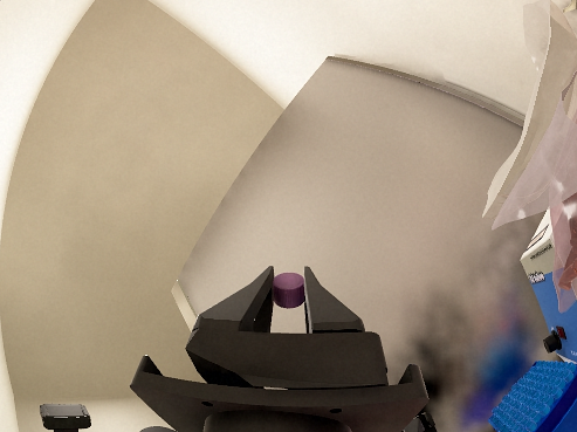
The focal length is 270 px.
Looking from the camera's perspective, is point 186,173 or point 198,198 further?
point 198,198

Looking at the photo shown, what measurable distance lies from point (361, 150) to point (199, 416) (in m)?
0.528

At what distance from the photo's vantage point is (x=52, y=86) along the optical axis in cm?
86.3

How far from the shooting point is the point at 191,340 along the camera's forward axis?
0.084 m

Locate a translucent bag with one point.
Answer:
(553,163)

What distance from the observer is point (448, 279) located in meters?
0.358

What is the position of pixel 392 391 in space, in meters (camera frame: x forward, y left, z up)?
(0.064, -0.031, -0.053)

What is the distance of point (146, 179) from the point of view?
4.938ft

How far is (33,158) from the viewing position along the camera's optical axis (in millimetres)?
960

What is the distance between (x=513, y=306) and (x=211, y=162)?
1758 mm

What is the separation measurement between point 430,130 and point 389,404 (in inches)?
19.84

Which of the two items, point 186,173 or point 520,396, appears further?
point 186,173

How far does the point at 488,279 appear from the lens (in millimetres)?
319

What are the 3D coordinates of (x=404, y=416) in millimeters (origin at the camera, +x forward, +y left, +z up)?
(68, -39, -69)

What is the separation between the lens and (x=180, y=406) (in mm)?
71

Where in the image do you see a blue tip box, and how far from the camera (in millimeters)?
(549, 418), 94 millimeters

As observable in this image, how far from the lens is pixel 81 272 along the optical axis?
4.775 feet

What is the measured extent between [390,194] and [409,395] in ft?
1.429

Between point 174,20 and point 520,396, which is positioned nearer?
point 520,396
